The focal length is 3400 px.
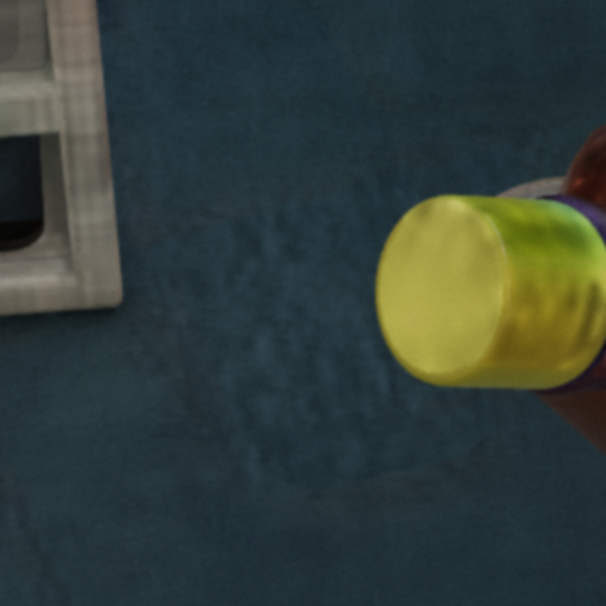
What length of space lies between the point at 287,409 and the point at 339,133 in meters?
0.11

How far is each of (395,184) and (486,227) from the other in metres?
0.37

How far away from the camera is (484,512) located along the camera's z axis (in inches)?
31.67

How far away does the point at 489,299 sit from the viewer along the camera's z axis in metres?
0.52

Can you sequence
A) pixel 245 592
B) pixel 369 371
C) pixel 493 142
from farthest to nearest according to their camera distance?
pixel 493 142 > pixel 369 371 > pixel 245 592

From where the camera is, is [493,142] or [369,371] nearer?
[369,371]

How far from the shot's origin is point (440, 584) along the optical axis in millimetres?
787

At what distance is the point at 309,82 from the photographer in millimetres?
930

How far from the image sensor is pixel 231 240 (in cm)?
88.0

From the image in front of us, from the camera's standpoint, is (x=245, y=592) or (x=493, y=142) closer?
(x=245, y=592)

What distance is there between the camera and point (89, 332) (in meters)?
0.85

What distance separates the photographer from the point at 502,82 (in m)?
0.93

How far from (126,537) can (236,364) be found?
6.5 cm

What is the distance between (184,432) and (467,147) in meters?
0.13

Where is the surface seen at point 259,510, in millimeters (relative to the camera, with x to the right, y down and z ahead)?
(-10, 49, 806)

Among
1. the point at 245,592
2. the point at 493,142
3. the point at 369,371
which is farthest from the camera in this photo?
the point at 493,142

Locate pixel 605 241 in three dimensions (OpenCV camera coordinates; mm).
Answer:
(48, -10, 541)

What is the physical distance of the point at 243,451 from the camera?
82.1 cm

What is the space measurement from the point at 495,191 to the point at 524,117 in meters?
0.03

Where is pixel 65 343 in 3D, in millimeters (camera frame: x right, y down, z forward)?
(-60, 10, 852)

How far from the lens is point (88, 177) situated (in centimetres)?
83.1

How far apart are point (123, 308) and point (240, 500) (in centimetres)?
7.6
